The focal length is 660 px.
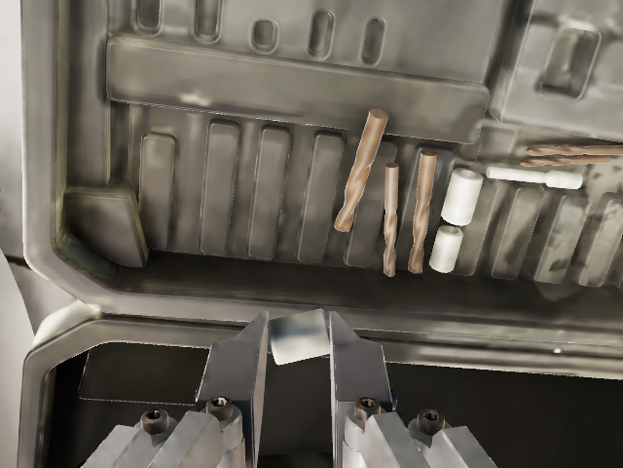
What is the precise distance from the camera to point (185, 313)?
0.231 metres

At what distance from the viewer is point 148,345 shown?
25.8cm

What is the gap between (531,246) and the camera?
0.896 ft

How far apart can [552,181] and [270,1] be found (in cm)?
12.7

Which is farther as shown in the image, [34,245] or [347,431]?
[34,245]

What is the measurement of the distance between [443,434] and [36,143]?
142 mm

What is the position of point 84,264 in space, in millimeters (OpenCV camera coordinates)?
(-76, 10, 220)

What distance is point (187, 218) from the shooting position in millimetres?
242

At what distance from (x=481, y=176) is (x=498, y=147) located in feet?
0.055

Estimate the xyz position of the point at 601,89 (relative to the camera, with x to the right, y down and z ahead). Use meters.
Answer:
(0.102, -0.051, 0.232)

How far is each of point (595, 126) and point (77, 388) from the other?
0.725 ft

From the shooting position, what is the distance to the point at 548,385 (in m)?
0.305

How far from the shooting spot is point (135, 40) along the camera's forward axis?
0.203m

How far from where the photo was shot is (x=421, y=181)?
0.239m

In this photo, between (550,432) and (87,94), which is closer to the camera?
(87,94)

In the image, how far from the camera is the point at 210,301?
0.756ft

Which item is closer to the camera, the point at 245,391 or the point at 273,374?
the point at 245,391
